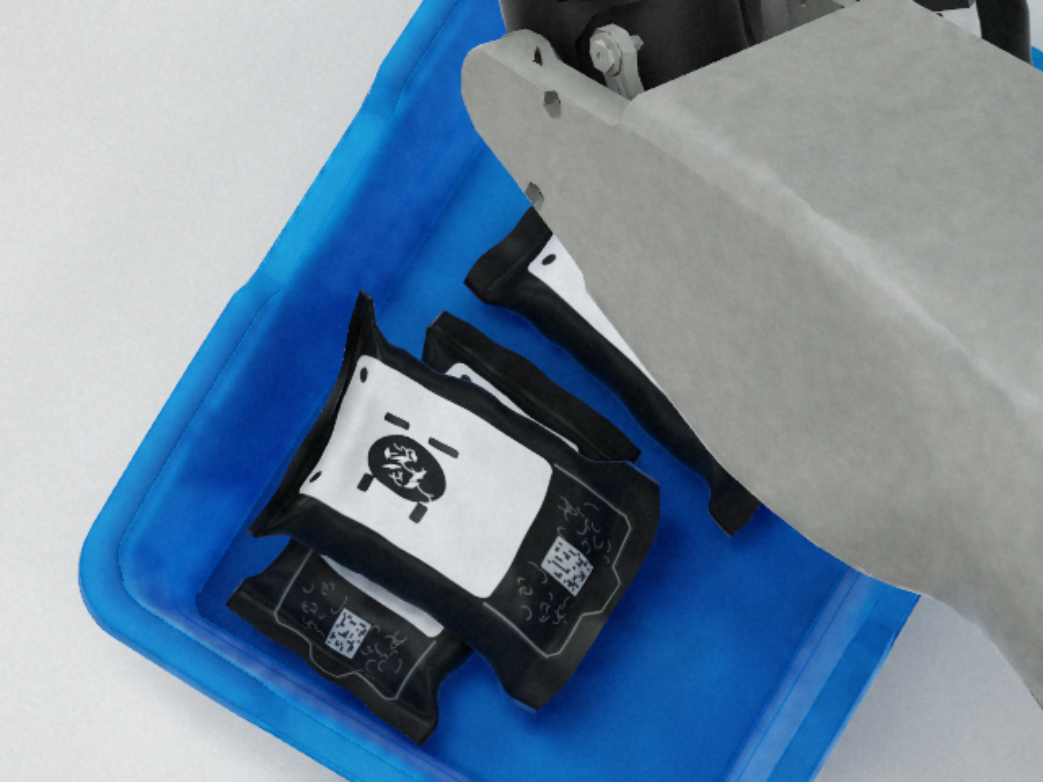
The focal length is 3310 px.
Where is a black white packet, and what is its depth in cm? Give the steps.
Pixel: (403, 489)
Edges: (317, 418), (614, 608)
Size in the image = sqrt((614 - 317)**2 + (608 - 418)**2) = 353 px
Actual size ~ 11.5 cm
Distance from the camera = focal length * actual size / size in the image = 3310 * 11.5 / 353 = 107.8 cm
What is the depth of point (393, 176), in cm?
111.9
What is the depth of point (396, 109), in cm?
110.3
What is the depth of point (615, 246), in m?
0.80
